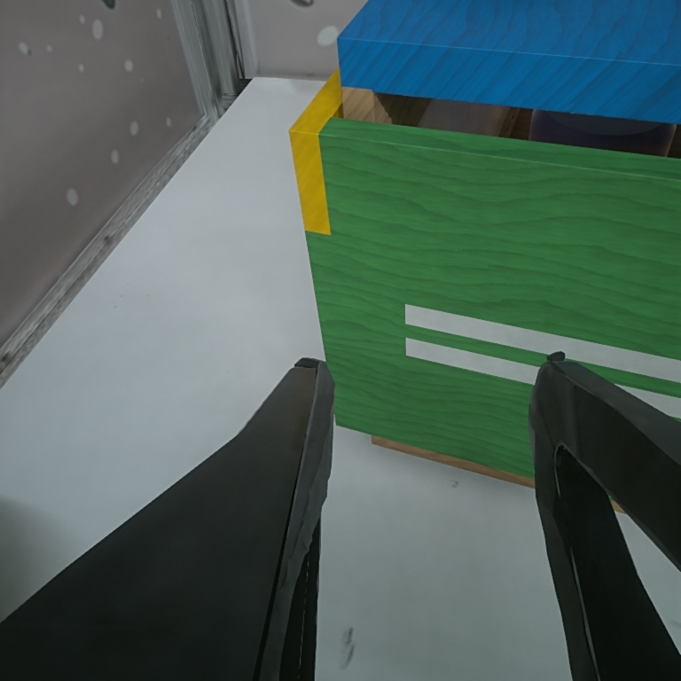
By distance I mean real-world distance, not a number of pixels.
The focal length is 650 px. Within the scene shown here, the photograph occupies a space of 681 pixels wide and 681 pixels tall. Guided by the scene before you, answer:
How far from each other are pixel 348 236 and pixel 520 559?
5.19 inches

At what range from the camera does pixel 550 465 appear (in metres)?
0.096

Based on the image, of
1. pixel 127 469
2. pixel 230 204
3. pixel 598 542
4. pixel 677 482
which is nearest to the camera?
pixel 677 482

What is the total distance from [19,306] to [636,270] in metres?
0.357

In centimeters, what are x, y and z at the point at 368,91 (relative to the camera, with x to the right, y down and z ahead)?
(0.6, -5.7, 15.0)

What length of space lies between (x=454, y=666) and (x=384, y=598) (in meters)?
0.030

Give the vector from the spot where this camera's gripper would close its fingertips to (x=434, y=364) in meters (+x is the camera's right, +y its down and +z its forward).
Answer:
(0.015, -0.001, 0.094)

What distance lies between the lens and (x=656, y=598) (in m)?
0.214

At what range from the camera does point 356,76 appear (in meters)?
0.148

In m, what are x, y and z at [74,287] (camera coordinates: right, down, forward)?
(-0.171, -0.034, 0.420)

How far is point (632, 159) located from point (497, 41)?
0.037 m

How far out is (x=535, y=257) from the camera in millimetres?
154

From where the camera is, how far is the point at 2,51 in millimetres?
349

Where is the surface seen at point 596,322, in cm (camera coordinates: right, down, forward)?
(6.3, -0.4, 16.2)

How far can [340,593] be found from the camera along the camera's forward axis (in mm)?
224

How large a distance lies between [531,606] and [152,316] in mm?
215

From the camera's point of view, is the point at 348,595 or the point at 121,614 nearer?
the point at 121,614

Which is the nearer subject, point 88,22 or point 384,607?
point 384,607

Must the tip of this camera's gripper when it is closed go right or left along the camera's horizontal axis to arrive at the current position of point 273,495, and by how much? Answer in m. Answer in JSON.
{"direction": "left", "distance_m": 0.019}

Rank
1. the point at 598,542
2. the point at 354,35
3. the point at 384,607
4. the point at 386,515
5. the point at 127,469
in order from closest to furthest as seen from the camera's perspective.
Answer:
the point at 598,542 < the point at 354,35 < the point at 384,607 < the point at 386,515 < the point at 127,469

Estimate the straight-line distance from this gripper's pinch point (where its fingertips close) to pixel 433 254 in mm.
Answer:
70

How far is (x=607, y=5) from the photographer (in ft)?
0.467

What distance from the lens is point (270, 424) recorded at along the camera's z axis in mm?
75

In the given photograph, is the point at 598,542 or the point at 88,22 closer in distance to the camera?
the point at 598,542

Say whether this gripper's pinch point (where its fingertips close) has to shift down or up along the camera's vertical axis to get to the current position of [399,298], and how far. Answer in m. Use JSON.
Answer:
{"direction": "up", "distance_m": 0.020}

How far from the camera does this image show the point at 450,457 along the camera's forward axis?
0.248 meters
